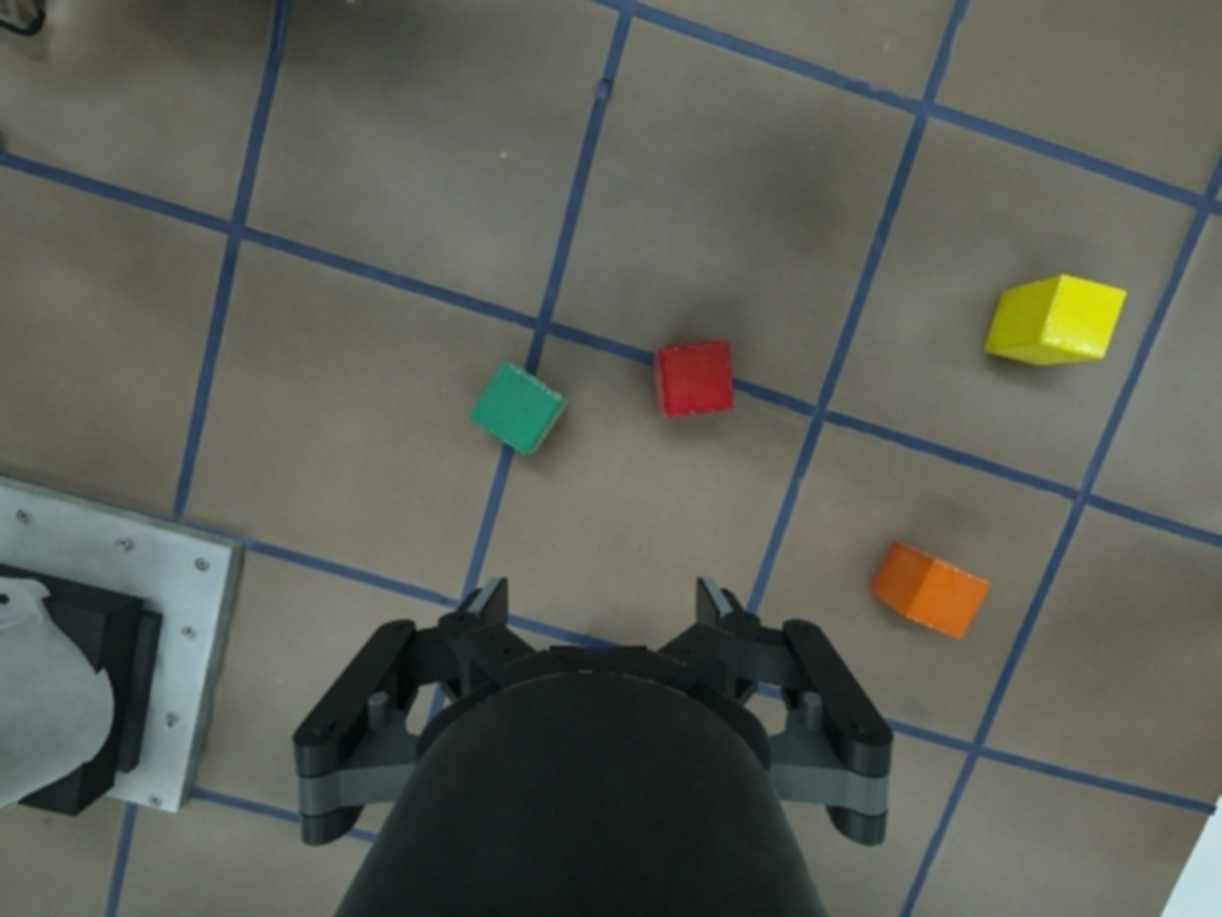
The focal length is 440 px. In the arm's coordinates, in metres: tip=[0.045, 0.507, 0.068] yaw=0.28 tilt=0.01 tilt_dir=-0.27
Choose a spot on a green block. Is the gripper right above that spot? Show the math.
Green block: at (520, 421)
Where the gripper would land: (603, 509)
Gap right in the image ~ -0.059 m
Gap up in the image ~ 0.075 m
Image right, in the arm's axes = (cos(yaw), sin(yaw)) = (cos(0.28), sin(0.28)) = (0.961, 0.276)
Image up, in the arm's axes = (-sin(yaw), cos(yaw)) = (-0.276, 0.961)
Move = gap right * image right + gap up * image up = -0.059 * (0.961, 0.276) + 0.075 * (-0.276, 0.961) = (-0.077, 0.056) m
Target = tip + move = (0.045, 0.507) + (-0.077, 0.056) = (-0.032, 0.563) m
Length of the move = sqrt((-0.077)**2 + 0.056**2) = 0.095 m
Lined up (within 0.02 m)? 0.095 >= 0.02, so no
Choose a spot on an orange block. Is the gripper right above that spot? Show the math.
Orange block: at (946, 610)
Where the gripper would land: (603, 509)
Gap right in the image ~ 0.259 m
Gap up in the image ~ -0.065 m
Image right, in the arm's axes = (cos(yaw), sin(yaw)) = (cos(0.28), sin(0.28)) = (0.961, 0.276)
Image up, in the arm's axes = (-sin(yaw), cos(yaw)) = (-0.276, 0.961)
Move = gap right * image right + gap up * image up = 0.259 * (0.961, 0.276) + (-0.065) * (-0.276, 0.961) = (0.267, 0.009) m
Target = tip + move = (0.045, 0.507) + (0.267, 0.009) = (0.312, 0.516) m
Length of the move = sqrt(0.267**2 + 0.009**2) = 0.267 m
Lined up (within 0.02 m)? 0.267 >= 0.02, so no
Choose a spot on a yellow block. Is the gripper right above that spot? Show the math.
Yellow block: at (1026, 325)
Where the gripper would land: (603, 509)
Gap right in the image ~ 0.311 m
Gap up in the image ~ 0.147 m
Image right, in the arm's axes = (cos(yaw), sin(yaw)) = (cos(0.28), sin(0.28)) = (0.961, 0.276)
Image up, in the arm's axes = (-sin(yaw), cos(yaw)) = (-0.276, 0.961)
Move = gap right * image right + gap up * image up = 0.311 * (0.961, 0.276) + 0.147 * (-0.276, 0.961) = (0.258, 0.227) m
Target = tip + move = (0.045, 0.507) + (0.258, 0.227) = (0.303, 0.734) m
Length of the move = sqrt(0.258**2 + 0.227**2) = 0.344 m
Lined up (within 0.02 m)? 0.344 >= 0.02, so no
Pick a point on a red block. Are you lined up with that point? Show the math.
Red block: at (688, 379)
Where the gripper would land: (603, 509)
Gap right in the image ~ 0.060 m
Gap up in the image ~ 0.106 m
Image right, in the arm's axes = (cos(yaw), sin(yaw)) = (cos(0.28), sin(0.28)) = (0.961, 0.276)
Image up, in the arm's axes = (-sin(yaw), cos(yaw)) = (-0.276, 0.961)
Move = gap right * image right + gap up * image up = 0.060 * (0.961, 0.276) + 0.106 * (-0.276, 0.961) = (0.028, 0.118) m
Target = tip + move = (0.045, 0.507) + (0.028, 0.118) = (0.073, 0.625) m
Length of the move = sqrt(0.028**2 + 0.118**2) = 0.121 m
Lined up (within 0.02 m)? 0.121 >= 0.02, so no
